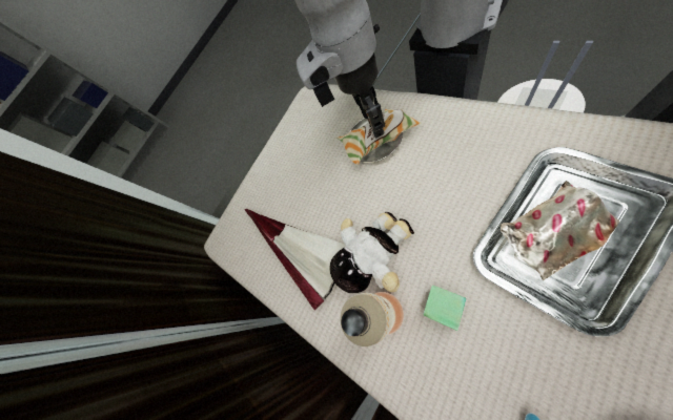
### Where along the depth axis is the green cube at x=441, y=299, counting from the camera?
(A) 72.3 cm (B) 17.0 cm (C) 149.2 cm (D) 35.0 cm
D

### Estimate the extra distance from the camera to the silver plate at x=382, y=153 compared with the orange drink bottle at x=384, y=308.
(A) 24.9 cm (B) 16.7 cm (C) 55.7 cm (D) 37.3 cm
A

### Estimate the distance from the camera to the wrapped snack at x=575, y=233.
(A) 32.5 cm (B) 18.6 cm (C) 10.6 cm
A

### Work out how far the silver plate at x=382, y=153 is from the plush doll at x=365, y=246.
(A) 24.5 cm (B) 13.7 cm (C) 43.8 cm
A

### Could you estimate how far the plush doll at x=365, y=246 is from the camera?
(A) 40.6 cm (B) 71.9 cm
A

